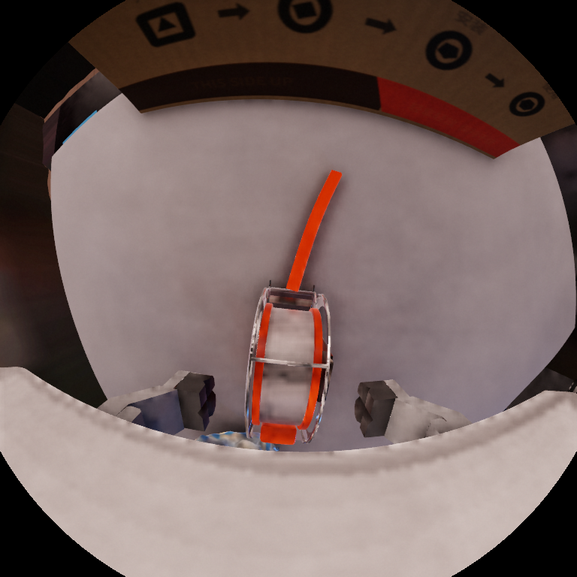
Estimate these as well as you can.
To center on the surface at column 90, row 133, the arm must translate left.
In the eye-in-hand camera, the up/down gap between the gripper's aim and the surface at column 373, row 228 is 0.074 m up.
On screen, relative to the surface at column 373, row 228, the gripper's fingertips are lower.
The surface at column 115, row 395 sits 0.144 m from the gripper's fingertips.
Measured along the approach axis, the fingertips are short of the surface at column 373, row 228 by 0.037 m.
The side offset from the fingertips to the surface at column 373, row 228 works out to 0.048 m right.
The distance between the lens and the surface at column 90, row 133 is 0.106 m.
